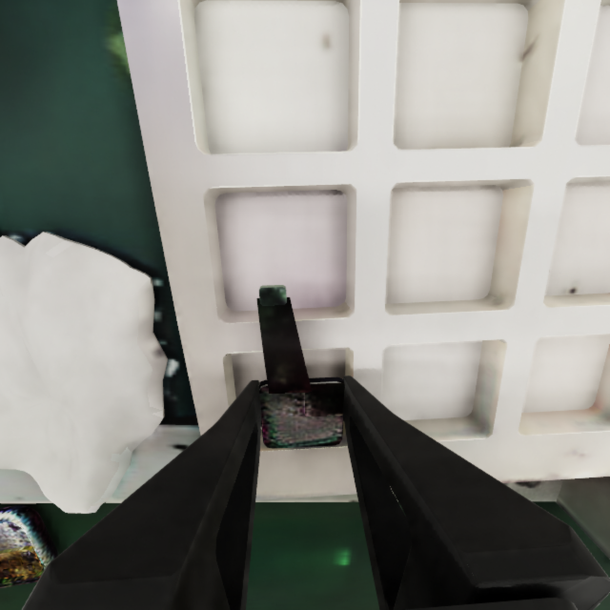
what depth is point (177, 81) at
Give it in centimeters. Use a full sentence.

Seen from the camera, point (177, 81) lies at a depth of 9.1 cm.

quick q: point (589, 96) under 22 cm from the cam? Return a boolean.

True

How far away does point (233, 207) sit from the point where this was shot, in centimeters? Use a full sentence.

Point (233, 207) has a depth from the camera of 11.6 cm.

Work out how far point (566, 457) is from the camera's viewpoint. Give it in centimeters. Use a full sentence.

In this image, the depth of point (566, 457) is roughly 14.3 cm.

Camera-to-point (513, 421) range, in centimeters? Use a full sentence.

Measured from the camera, point (513, 421) is 13.6 cm away.

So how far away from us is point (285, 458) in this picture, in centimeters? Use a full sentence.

From the look of it, point (285, 458) is 13.5 cm from the camera.

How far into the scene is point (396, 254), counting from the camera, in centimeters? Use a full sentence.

The camera is separated from point (396, 254) by 12.6 cm.

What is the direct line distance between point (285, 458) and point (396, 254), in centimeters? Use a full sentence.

The distance separating point (285, 458) and point (396, 254) is roughly 10.0 cm.

